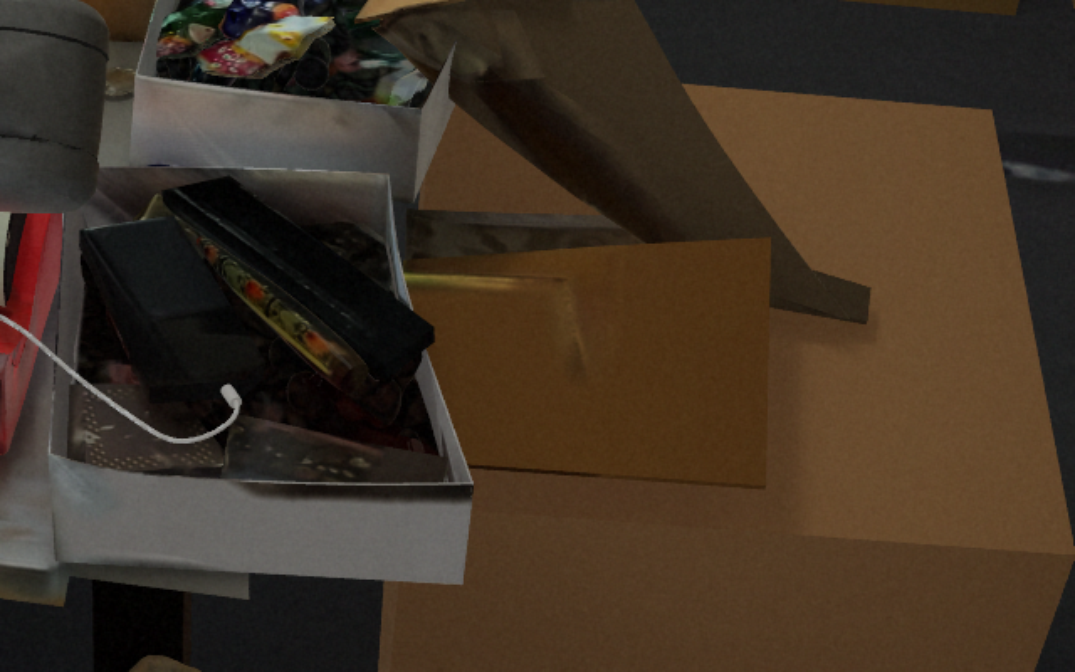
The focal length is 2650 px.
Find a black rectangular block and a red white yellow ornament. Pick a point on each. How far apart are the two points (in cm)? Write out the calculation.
Black rectangular block: pixel (177, 289), depth ~ 176.3 cm
Red white yellow ornament: pixel (276, 41), depth ~ 196.5 cm
Difference in the image plane ~ 19.3 cm
Depth difference = 196.5 - 176.3 = 20.2 cm
Distance = sqrt(difference in the image plane**2 + depth difference**2) = sqrt(19.3**2 + 20.2**2) = 27.9 cm
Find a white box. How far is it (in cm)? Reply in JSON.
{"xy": [267, 516], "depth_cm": 168.1}
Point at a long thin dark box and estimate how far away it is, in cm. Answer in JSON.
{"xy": [343, 370], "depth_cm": 171.1}
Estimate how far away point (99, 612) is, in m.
2.019
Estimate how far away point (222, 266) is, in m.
1.781
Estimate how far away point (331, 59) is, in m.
2.039
